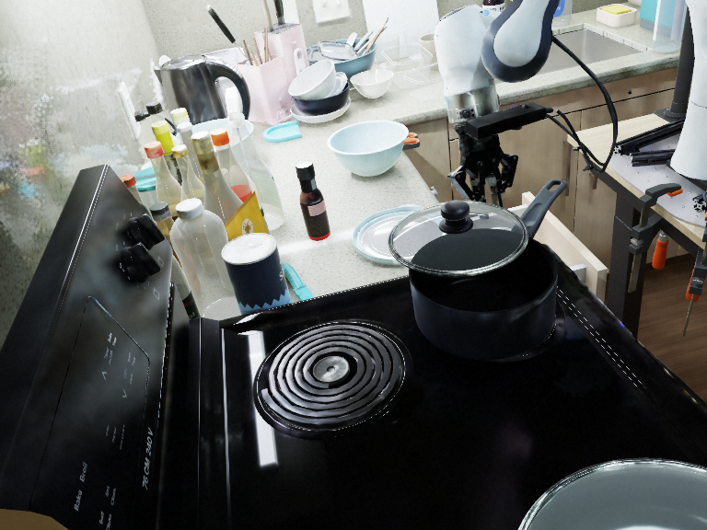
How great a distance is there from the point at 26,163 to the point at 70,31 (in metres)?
0.445

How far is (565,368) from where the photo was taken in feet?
2.476

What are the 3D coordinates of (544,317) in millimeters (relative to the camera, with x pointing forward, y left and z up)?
(748, -238, -66)

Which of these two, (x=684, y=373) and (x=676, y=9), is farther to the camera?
(x=684, y=373)

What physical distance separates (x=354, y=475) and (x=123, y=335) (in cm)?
29.2

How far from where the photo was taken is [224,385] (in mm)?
806

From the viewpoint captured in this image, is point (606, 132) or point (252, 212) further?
point (606, 132)

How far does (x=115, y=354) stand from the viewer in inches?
21.99

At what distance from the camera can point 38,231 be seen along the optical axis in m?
0.742

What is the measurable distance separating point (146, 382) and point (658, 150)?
1.190 m

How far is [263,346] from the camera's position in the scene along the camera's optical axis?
0.876 metres

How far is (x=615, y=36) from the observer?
196.0 centimetres

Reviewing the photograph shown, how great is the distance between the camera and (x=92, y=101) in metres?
1.112

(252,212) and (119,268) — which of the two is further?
(252,212)

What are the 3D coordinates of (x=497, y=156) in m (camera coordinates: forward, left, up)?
(1.072, -0.257, 0.193)

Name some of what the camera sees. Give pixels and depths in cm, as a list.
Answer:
- blue salt can [259, 253]: 91.6 cm
- black saucepan [520, 306]: 71.3 cm
- clear container [407, 63]: 177.9 cm
- light blue bowl [365, 154]: 129.3 cm

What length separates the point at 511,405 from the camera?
0.719 metres

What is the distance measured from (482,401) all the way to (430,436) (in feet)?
0.268
